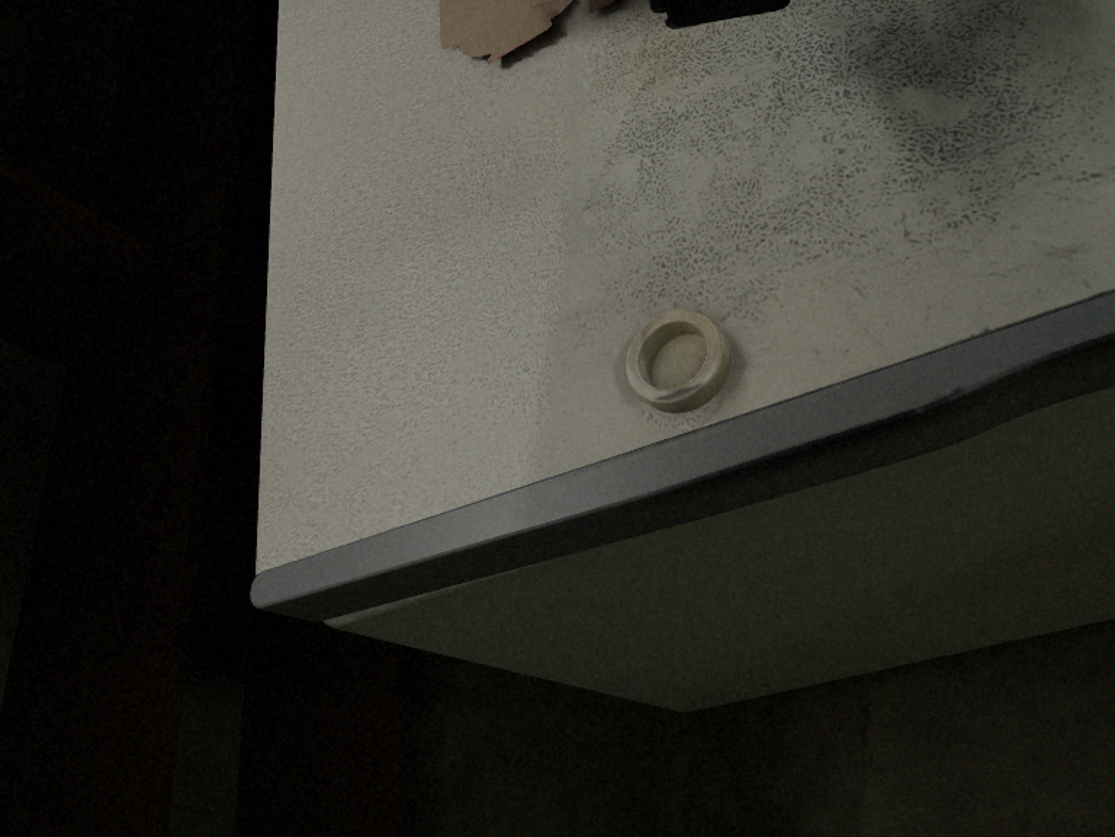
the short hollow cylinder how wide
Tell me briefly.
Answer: Roughly 2.4 inches.
